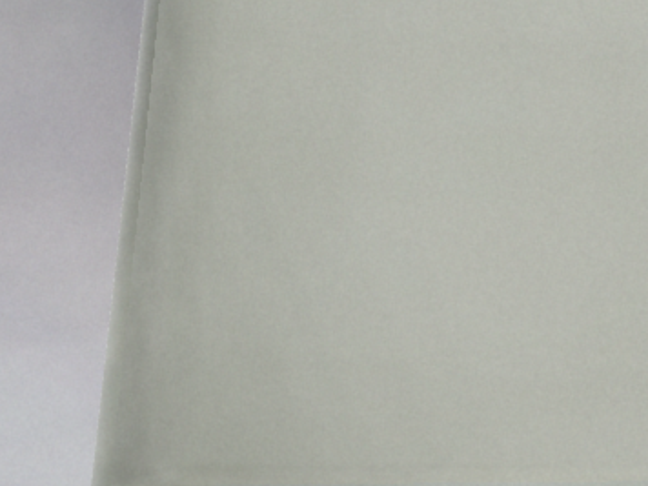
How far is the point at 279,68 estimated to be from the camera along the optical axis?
0.319 ft

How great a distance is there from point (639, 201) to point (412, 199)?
0.044 feet

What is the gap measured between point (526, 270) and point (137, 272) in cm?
2.3

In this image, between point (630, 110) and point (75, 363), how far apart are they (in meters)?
0.138

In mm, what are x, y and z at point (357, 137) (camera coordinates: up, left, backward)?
(6, -2, -94)

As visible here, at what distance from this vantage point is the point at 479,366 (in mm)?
86

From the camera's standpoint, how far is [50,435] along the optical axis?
0.787 ft

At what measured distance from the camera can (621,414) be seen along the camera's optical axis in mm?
84

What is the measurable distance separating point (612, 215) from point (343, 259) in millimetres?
16

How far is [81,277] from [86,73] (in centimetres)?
4.2

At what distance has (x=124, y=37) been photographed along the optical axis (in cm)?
15.9

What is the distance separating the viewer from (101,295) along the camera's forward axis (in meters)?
0.203

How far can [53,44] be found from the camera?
0.160 metres

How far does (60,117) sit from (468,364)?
9.4 cm

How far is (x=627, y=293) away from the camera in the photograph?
0.288 ft

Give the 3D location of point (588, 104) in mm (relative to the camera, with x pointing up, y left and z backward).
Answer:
(9, -16, -95)

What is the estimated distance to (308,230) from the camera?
0.091 m

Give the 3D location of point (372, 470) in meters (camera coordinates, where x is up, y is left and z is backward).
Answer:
(-0.012, -0.003, -0.083)
